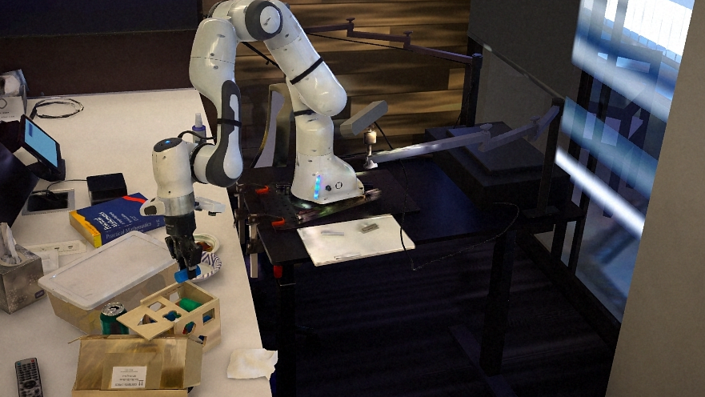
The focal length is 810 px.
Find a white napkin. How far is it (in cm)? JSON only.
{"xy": [265, 359], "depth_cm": 205.6}
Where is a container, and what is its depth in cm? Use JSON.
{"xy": [138, 258], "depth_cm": 224.1}
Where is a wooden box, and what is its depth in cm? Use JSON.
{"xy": [214, 334], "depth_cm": 209.9}
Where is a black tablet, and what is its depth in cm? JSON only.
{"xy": [44, 142], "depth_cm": 289.2}
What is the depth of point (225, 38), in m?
2.023
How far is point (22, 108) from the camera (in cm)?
329.5
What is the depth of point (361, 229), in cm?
239.5
